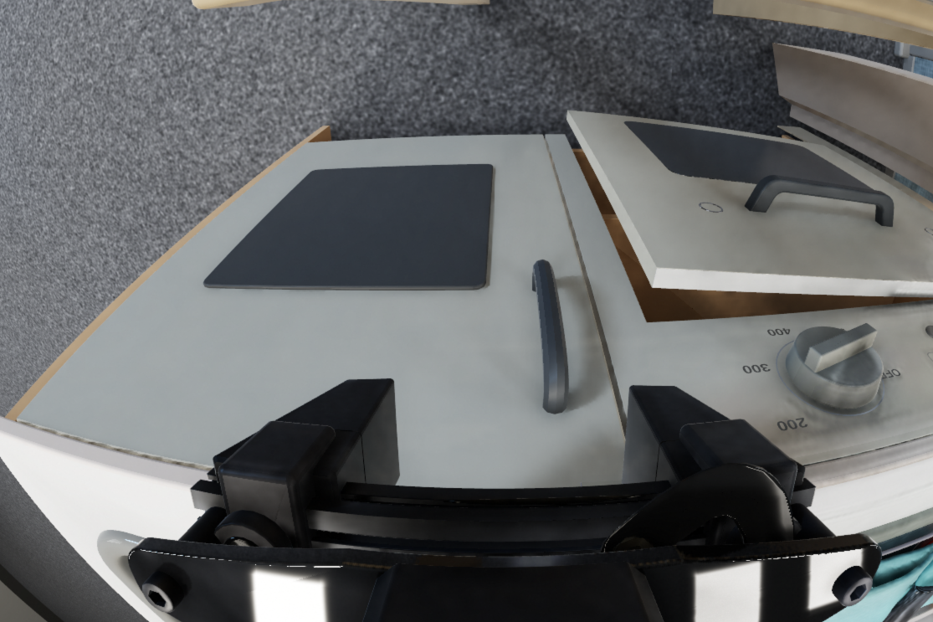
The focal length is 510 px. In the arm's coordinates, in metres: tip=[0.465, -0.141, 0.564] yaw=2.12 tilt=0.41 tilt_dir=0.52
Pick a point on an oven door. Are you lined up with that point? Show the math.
Oven door: at (689, 228)
Spot straight below the gripper: (504, 79)
Error right in the picture ≈ 0.093 m
Error up in the picture ≈ -0.018 m
Picture right, in the arm's axes = (cos(yaw), sin(yaw)) = (cos(2.12), sin(2.12)) = (-0.522, 0.853)
Picture up, in the arm's axes = (-sin(yaw), cos(yaw)) = (-0.853, -0.522)
Move = error right × picture right + error up × picture up = 0.093 × (-0.522, 0.853) + (-0.018) × (-0.853, -0.522) = (-0.033, 0.089) m
Goal = tip + move = (0.465, -0.141) + (-0.033, 0.089) = (0.432, -0.052) m
Length of the move = √((-0.033)² + 0.089²) = 0.095 m
Lined up (within 0.02 m)? 0.095 ≥ 0.02, so no
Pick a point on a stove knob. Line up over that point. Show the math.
Stove knob: at (840, 372)
Spot straight below the gripper: (504, 79)
Error right in the picture ≈ 0.131 m
Error up in the picture ≈ -0.033 m
Picture right, in the arm's axes = (cos(yaw), sin(yaw)) = (cos(2.12), sin(2.12)) = (-0.522, 0.853)
Picture up, in the arm's axes = (-sin(yaw), cos(yaw)) = (-0.853, -0.522)
Move = error right × picture right + error up × picture up = 0.131 × (-0.522, 0.853) + (-0.033) × (-0.853, -0.522) = (-0.040, 0.129) m
Goal = tip + move = (0.465, -0.141) + (-0.040, 0.129) = (0.425, -0.012) m
Length of the move = √((-0.040)² + 0.129²) = 0.135 m
Lined up before moving (within 0.02 m)? 0.135 ≥ 0.02, so no
